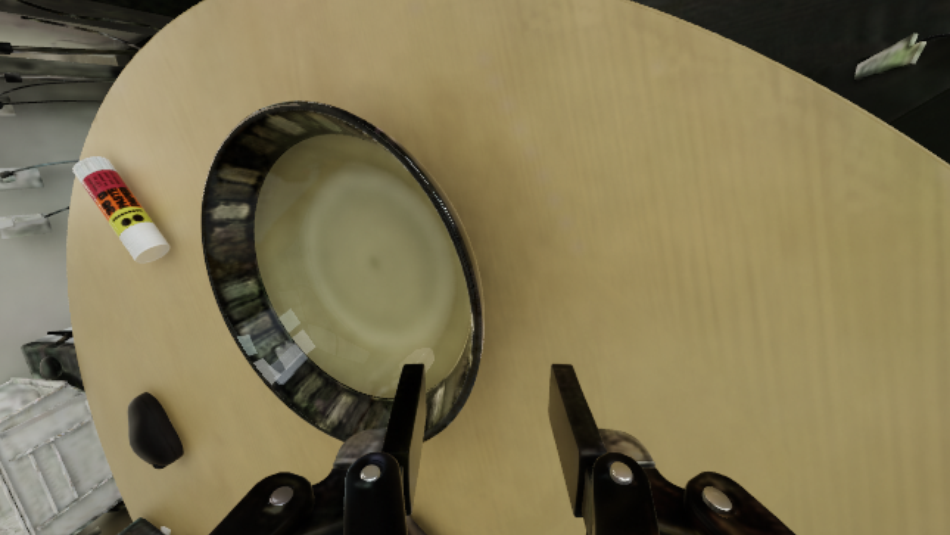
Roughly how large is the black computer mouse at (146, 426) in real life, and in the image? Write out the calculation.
True size ≈ 8.9 cm
Edges: (133, 399), (166, 465)
Apparent size = sqrt((166 - 133)^2 + (465 - 399)^2) = 74 px
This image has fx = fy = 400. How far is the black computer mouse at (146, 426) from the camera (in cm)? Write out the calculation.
Distance = focal length * true size / apparent size = 400 * 8.9 / 74 = 48.1 cm
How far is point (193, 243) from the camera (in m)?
0.37
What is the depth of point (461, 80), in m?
0.22
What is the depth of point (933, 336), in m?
0.16
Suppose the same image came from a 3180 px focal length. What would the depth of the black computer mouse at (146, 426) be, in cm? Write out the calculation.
Distance = focal length * true size / apparent size = 3180 * 8.9 / 74 = 382.5 cm
